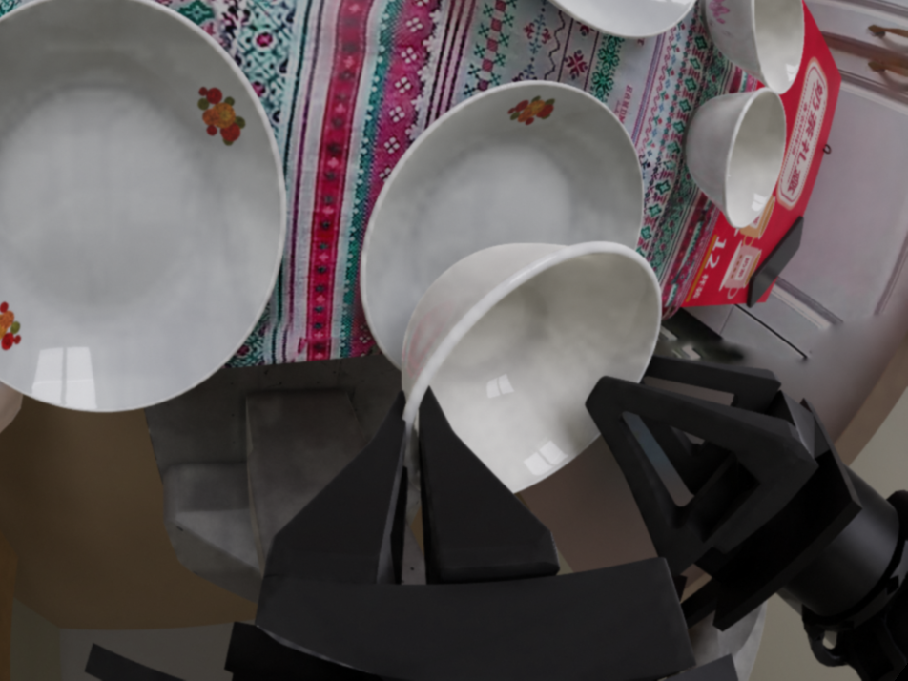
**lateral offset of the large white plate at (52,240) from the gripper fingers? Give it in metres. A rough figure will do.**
It comes to 0.16 metres to the left.

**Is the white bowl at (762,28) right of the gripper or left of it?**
Right for the white bowl at (762,28).

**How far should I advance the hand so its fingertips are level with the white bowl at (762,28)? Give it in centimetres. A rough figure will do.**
Around 18 centimetres to go.

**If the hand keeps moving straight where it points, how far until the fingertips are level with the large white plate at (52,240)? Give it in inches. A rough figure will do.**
It's 1 inch.

